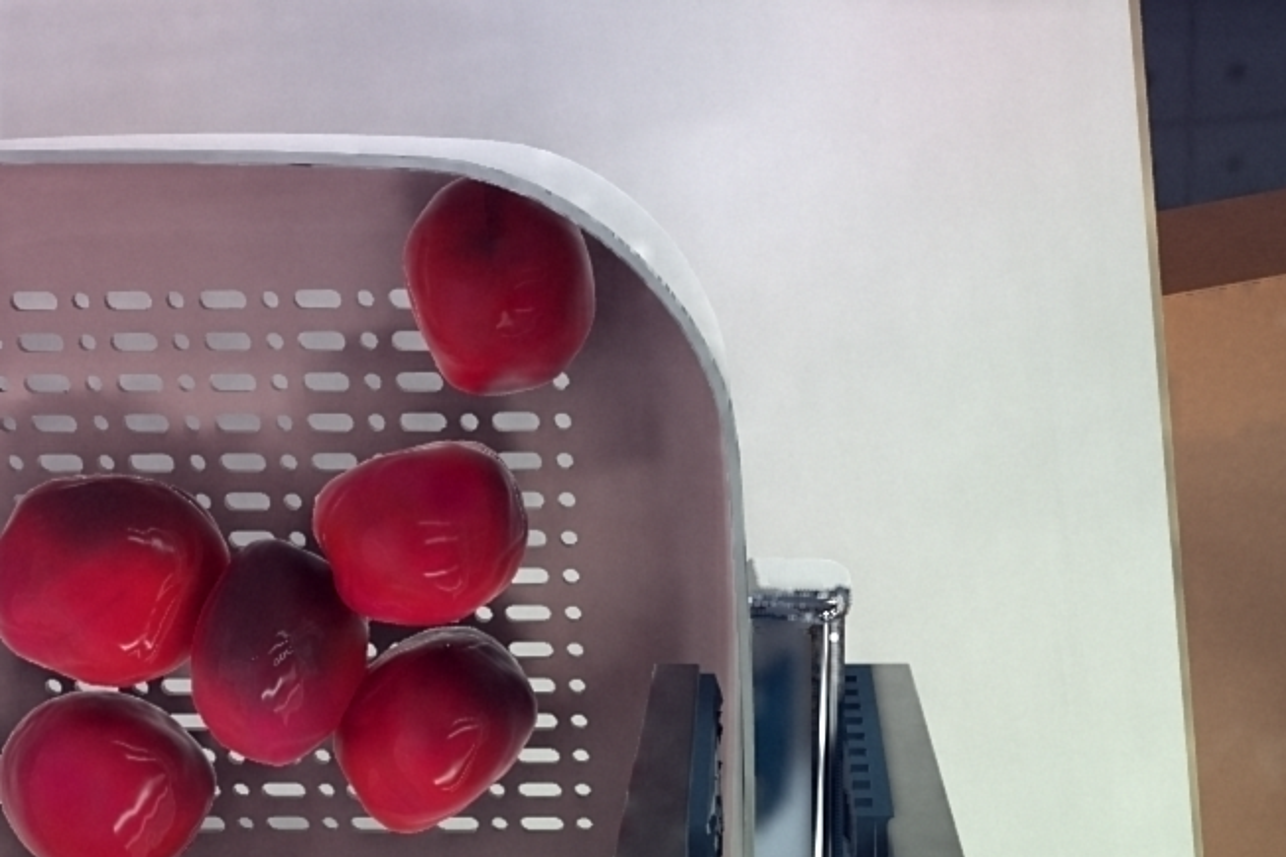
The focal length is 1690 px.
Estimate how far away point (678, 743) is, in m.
0.195
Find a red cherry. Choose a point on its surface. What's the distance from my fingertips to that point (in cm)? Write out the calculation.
Where the fingertips would meet: pixel (781, 747), depth: about 22.0 cm
Red cherry: pixel (308, 672), depth: about 23.8 cm
Forward = object depth - fingertip depth = 23.8 - 22.0 = 1.8 cm
Right of the fingertips: about -6.6 cm
Down from the fingertips: about -0.9 cm
Total distance = sqrt(forward^2 + right^2 + down^2) = sqrt(1.8^2 + (-6.6)^2 + (-0.9)^2) = 6.9 cm
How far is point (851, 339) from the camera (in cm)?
31.5
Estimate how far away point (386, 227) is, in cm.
24.6
